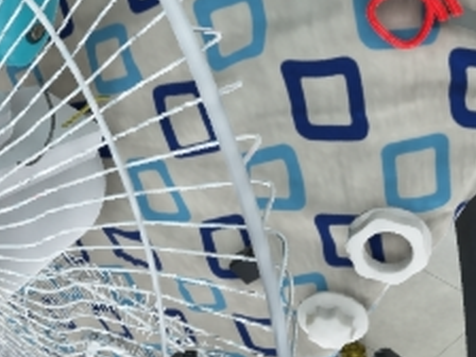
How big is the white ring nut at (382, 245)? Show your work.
Physical span: about 5.5 cm
Endpoints: (346, 245), (431, 245)
Apparent span = 431 - 346 = 85 px
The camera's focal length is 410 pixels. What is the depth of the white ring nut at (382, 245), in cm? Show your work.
Distance = focal length * physical span / apparent span = 410 * 5.5 / 85 = 26.5 cm
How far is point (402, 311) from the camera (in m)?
1.267
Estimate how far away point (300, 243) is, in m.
0.290
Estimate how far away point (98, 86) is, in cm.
27.0
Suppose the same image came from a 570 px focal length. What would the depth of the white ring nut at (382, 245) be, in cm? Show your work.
Distance = focal length * physical span / apparent span = 570 * 5.5 / 85 = 36.9 cm
